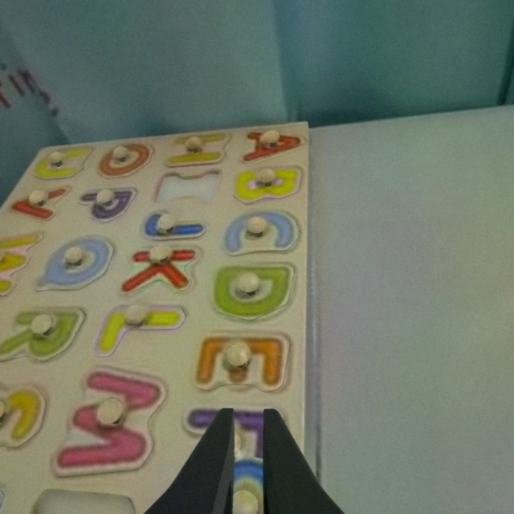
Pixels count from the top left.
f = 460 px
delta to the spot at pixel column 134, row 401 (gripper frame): left 5.1 cm; down 5.7 cm; forward 7.4 cm
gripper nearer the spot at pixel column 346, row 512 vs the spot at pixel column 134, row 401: the spot at pixel column 346, row 512
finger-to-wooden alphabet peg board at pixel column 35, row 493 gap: 12.5 cm
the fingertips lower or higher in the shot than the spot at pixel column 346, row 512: higher
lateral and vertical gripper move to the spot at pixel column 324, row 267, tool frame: right 3.7 cm; down 2.0 cm
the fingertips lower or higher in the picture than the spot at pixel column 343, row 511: higher
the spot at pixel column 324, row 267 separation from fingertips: 13.9 cm
